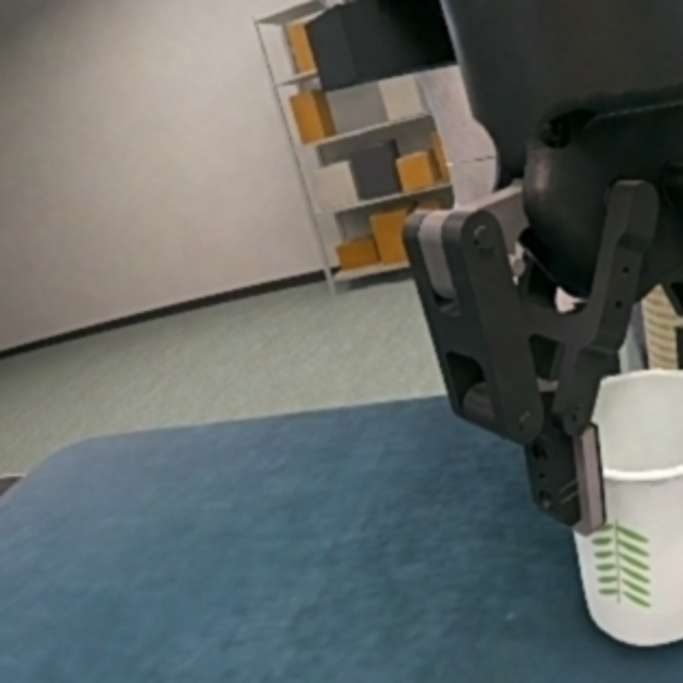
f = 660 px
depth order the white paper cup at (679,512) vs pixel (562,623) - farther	pixel (562,623)
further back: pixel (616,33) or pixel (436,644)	pixel (436,644)
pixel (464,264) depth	14 centimeters
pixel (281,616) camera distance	30 centimeters
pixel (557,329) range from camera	17 centimeters
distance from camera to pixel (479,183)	54 centimeters
